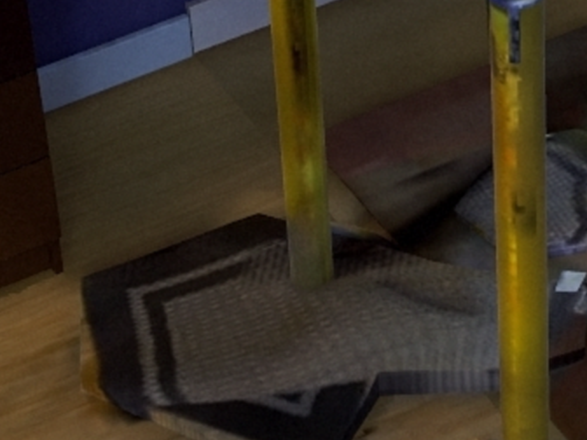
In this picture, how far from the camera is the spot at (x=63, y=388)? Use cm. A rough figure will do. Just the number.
424
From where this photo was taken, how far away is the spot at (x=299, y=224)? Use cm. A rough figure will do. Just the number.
419
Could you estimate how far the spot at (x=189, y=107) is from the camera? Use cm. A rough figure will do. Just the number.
473
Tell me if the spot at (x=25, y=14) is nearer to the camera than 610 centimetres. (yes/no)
yes
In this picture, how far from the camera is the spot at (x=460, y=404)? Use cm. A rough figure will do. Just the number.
417
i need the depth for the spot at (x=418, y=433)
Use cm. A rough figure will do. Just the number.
413
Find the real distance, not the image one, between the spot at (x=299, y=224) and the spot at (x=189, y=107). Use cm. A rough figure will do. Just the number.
61
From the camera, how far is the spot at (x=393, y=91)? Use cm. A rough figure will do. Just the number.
473
